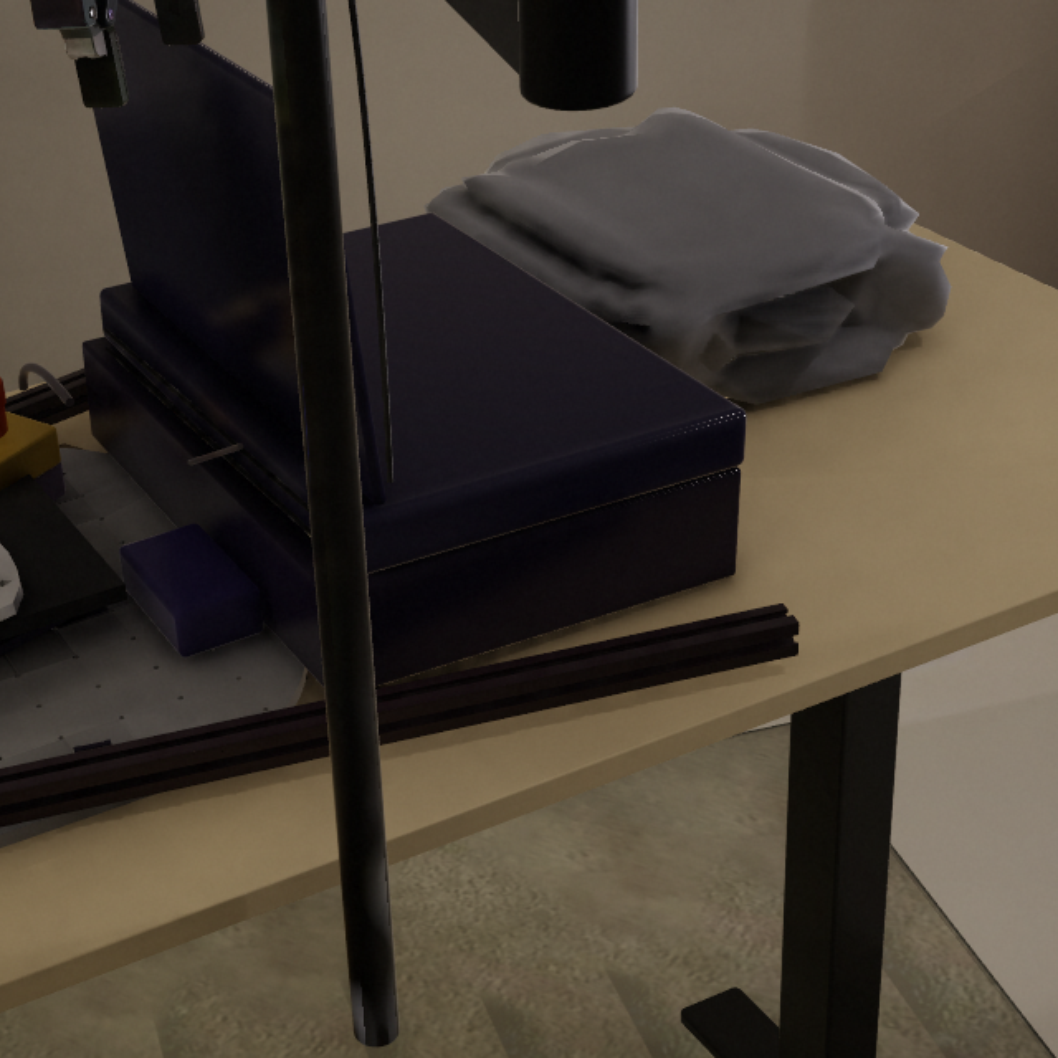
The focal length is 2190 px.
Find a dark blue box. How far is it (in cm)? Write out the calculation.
Pixel: (219, 615)
Edge pixels: (153, 621), (229, 557)
Apparent span = √((229 - 153)² + (621 - 557)²) = 99 px
Physical span ≈ 6.6 cm
Depth = focal length × physical span / apparent span = 2190 × 6.6 / 99 = 146.0 cm
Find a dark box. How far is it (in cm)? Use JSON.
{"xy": [509, 597], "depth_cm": 138.0}
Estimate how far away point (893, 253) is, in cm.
168.6
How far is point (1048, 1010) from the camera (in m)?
2.44
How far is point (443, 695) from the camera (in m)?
1.31
